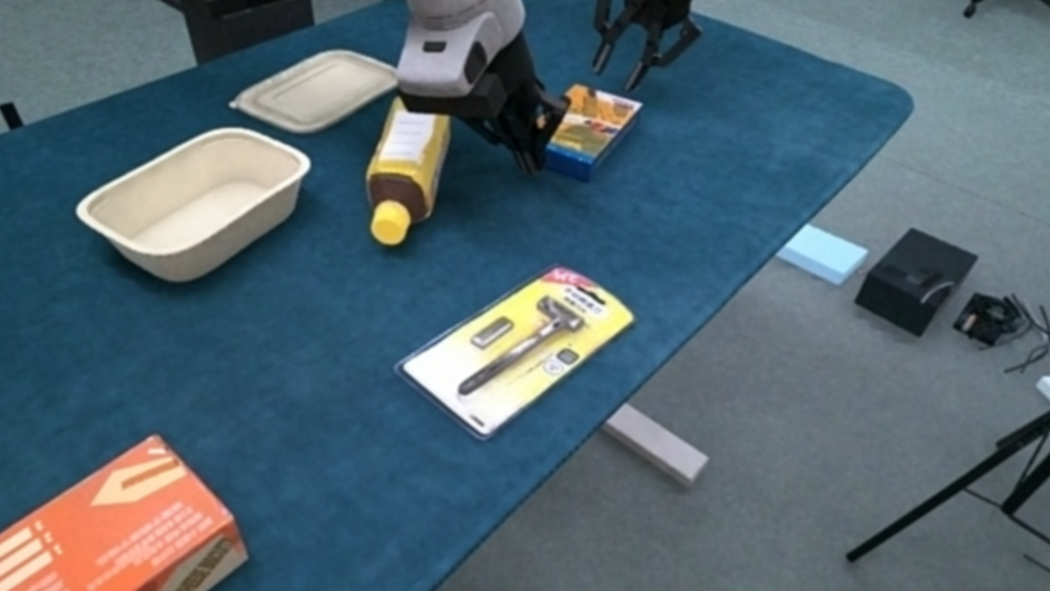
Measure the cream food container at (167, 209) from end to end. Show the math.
Physical size ≈ 18.9 cm
Edges: (118, 248), (300, 152)
Size in pixels = sqrt((300 - 118)^2 + (248 - 152)^2) = 206 px
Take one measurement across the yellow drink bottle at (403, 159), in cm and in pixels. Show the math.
Physical size ≈ 6.3 cm
Edges: (376, 150), (439, 172)
Size in pixels = sqrt((439 - 376)^2 + (172 - 150)^2) = 67 px
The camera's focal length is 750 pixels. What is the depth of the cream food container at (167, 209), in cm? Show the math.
Distance from the camera = focal length * physical size / size in pixels = 750 * 18.9 / 206 = 68.8 cm
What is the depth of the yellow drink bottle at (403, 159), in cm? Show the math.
Distance from the camera = focal length * physical size / size in pixels = 750 * 6.3 / 67 = 70.5 cm
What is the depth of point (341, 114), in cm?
86.9
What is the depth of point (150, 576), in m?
0.419
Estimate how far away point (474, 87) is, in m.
0.610
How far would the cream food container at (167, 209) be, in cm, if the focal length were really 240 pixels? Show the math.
Distance from the camera = focal length * physical size / size in pixels = 240 * 18.9 / 206 = 22.0 cm
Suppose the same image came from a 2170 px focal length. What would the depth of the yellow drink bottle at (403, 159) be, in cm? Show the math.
Distance from the camera = focal length * physical size / size in pixels = 2170 * 6.3 / 67 = 204.0 cm
